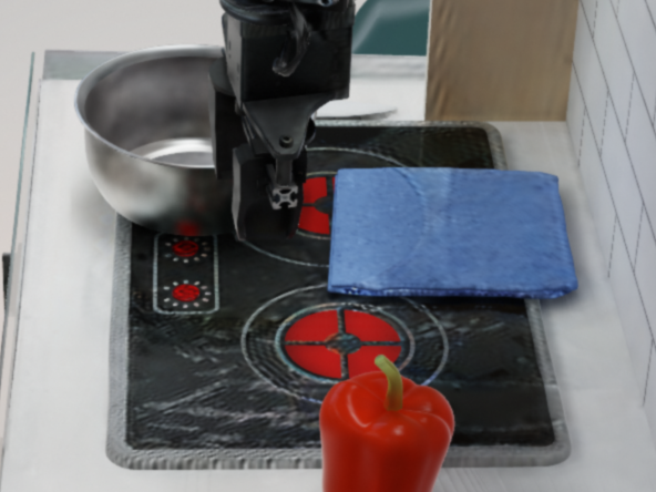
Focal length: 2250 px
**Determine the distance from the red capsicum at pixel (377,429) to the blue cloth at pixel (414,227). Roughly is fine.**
approx 0.22 m

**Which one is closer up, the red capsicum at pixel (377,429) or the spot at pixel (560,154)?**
The red capsicum at pixel (377,429) is the nearer one.

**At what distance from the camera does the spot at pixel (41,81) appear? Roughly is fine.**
Around 1.18 m.

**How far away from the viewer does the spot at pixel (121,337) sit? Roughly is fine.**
About 0.99 m from the camera.

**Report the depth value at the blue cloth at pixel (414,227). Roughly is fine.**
Approximately 1.06 m.

